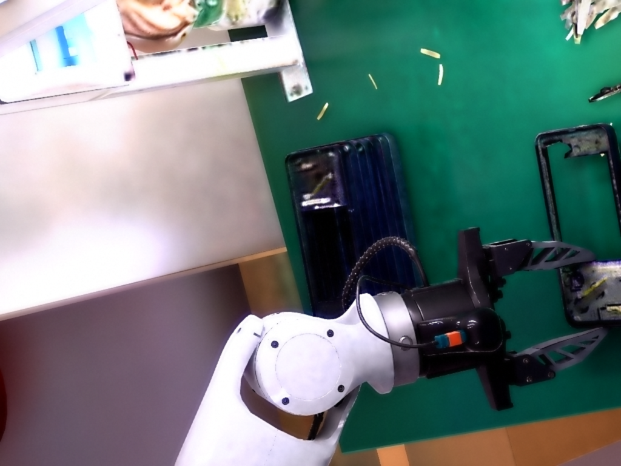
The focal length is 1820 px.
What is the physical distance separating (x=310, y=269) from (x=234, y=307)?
1398 millimetres

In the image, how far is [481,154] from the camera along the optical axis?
162.4 cm

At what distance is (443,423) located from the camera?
1.717 meters

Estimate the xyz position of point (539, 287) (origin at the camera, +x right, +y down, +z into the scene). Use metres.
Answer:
(0.201, 0.048, 1.601)

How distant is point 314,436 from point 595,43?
0.398 meters

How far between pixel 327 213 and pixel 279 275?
23.37 inches

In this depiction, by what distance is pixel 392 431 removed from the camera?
1770mm

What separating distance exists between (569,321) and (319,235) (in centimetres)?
29.6

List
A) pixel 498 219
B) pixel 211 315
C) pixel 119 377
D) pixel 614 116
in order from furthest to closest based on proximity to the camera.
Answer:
pixel 119 377, pixel 211 315, pixel 498 219, pixel 614 116

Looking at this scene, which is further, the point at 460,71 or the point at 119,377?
the point at 119,377

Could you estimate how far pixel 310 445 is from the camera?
1410mm

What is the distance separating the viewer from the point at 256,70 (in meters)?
1.736

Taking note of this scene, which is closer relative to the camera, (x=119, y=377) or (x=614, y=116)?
(x=614, y=116)

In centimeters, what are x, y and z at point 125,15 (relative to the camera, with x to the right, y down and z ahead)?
(-16.9, -19.9, 166.6)

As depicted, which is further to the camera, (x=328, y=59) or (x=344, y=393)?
(x=328, y=59)

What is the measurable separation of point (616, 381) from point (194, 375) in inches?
68.37

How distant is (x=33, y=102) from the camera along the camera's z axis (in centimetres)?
152.4

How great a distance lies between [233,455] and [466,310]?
22.3 cm

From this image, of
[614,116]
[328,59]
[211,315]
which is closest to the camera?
[614,116]

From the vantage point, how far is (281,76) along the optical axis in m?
1.795

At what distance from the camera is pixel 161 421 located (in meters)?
3.319

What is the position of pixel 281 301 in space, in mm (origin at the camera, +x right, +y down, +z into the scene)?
(-38, 88, 2334)

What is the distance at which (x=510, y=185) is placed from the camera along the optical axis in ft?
5.265
